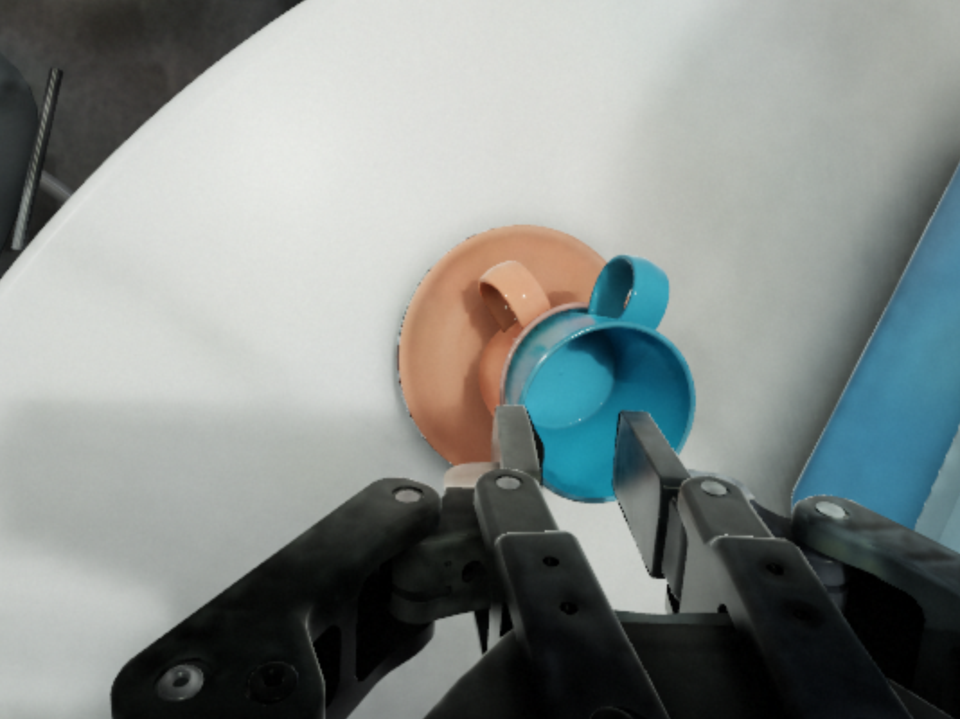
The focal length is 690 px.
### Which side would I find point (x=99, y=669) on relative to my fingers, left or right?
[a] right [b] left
b

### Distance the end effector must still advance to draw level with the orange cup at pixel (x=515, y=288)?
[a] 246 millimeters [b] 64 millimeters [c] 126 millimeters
b

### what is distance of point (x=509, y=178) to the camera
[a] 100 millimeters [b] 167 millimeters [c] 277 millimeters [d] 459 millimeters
c

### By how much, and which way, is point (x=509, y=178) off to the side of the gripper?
Left 6 millimeters.

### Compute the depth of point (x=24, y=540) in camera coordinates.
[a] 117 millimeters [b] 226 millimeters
b

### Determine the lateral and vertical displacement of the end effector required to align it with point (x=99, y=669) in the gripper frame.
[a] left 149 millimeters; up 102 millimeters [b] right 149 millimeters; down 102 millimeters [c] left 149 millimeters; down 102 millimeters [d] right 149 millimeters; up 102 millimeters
c

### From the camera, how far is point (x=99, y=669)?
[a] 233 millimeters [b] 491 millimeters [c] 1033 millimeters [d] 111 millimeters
a

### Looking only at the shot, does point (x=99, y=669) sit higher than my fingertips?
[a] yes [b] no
b

